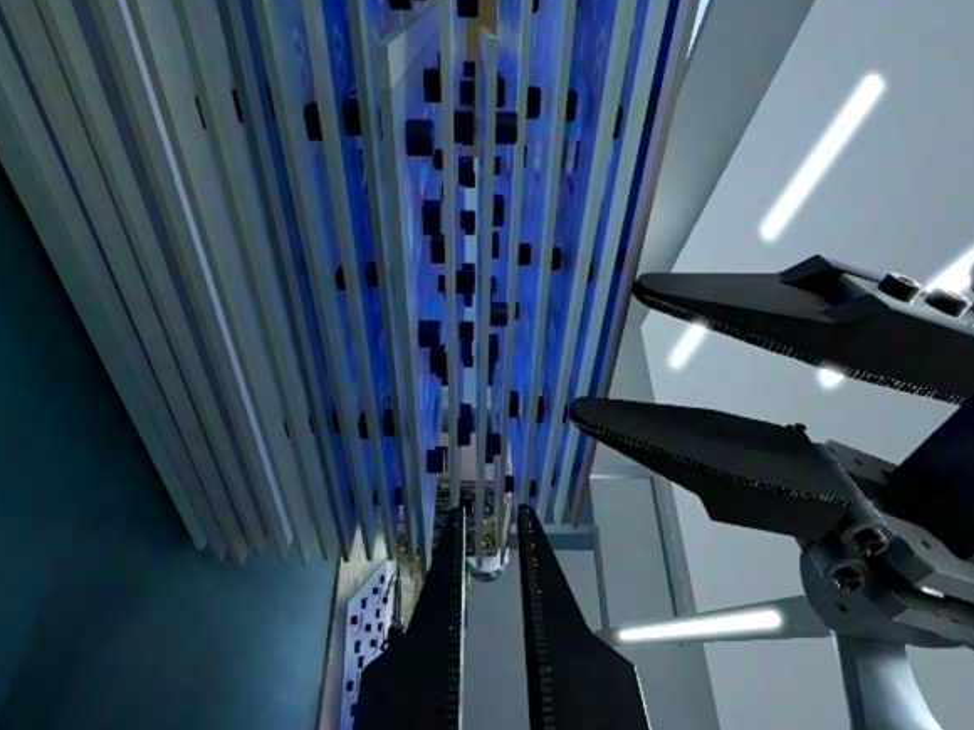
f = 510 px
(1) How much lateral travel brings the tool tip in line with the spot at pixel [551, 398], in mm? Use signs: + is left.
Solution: -18
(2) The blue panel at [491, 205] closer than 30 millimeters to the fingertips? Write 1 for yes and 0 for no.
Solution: 0
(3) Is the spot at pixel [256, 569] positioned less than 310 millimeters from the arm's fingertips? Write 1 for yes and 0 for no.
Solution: 1
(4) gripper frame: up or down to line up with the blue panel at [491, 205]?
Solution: up
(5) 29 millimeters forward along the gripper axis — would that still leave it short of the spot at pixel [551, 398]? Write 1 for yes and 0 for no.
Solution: 1
